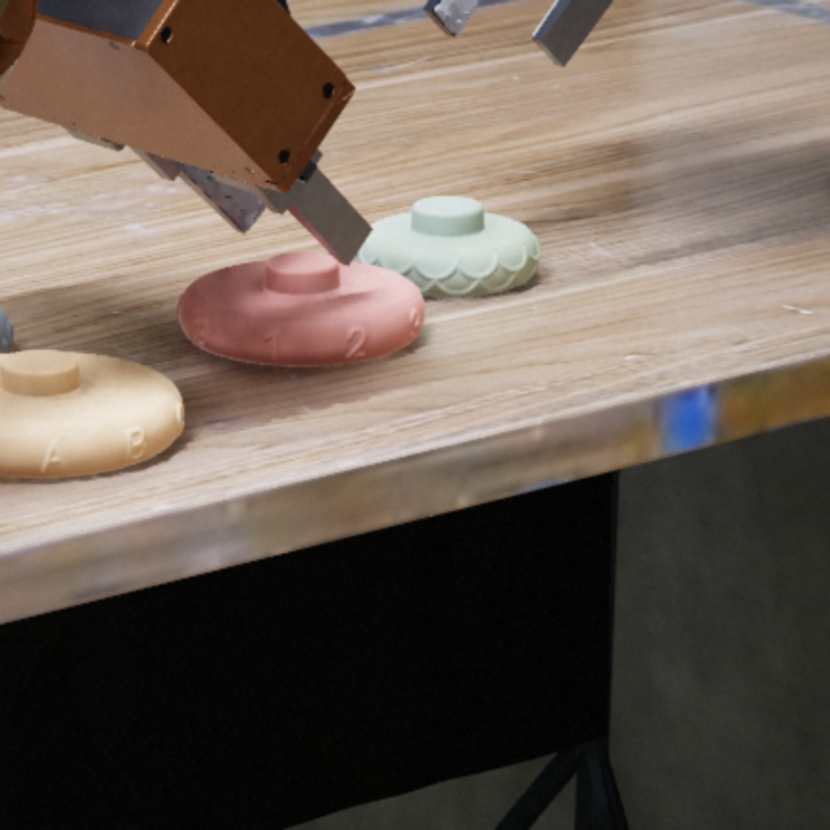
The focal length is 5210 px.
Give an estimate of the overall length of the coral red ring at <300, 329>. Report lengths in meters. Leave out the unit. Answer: 0.09
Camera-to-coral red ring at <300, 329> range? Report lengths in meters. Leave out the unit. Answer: 1.77
